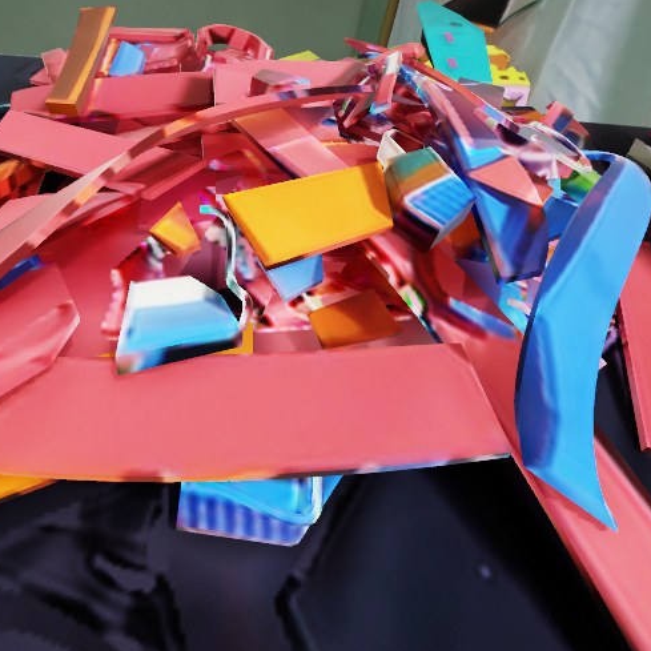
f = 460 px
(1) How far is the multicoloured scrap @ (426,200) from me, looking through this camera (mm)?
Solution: about 131 mm
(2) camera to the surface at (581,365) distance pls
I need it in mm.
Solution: about 101 mm
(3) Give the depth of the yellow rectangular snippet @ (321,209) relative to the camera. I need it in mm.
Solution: about 131 mm
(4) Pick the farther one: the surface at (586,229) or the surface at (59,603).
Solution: the surface at (586,229)
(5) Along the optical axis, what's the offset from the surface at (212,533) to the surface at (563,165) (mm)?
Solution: about 86 mm
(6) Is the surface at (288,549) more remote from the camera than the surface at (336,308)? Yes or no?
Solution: no
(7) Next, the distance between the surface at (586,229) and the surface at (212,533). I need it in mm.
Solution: about 117 mm
